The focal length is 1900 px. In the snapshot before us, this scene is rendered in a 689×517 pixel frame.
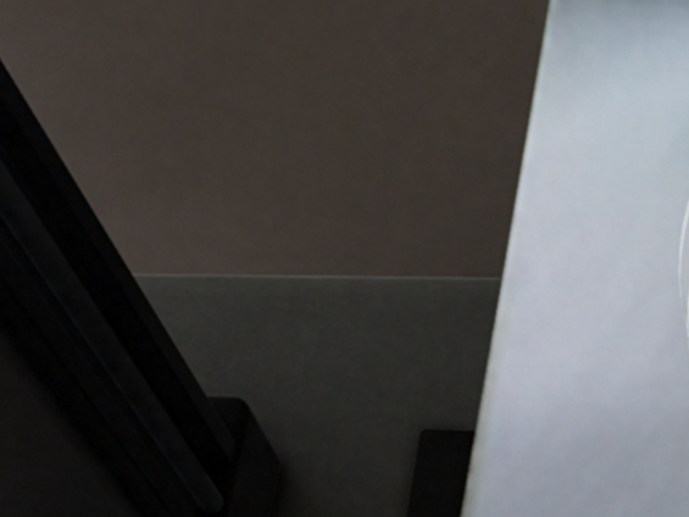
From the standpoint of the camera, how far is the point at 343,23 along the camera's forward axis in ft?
5.66

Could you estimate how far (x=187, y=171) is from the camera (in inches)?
65.89

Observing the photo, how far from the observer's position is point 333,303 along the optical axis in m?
1.31

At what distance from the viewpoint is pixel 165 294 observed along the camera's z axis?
1.35 meters

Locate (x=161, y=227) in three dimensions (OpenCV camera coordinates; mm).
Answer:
(-157, -26, 1645)

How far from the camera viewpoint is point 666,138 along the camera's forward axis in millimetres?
528

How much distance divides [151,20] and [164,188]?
0.20 metres

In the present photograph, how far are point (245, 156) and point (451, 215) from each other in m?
0.20

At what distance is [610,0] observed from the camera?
56.0cm

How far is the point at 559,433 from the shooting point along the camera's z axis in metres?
0.48

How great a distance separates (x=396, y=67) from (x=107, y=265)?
73.9 cm

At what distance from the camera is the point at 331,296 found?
131.7cm

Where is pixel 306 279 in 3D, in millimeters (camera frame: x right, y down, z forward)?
(-26, 15, 1340)

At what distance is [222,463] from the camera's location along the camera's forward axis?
1.16 metres

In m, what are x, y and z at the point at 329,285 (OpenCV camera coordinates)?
(-0.010, 0.019, 1.326)

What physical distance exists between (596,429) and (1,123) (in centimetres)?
47.4
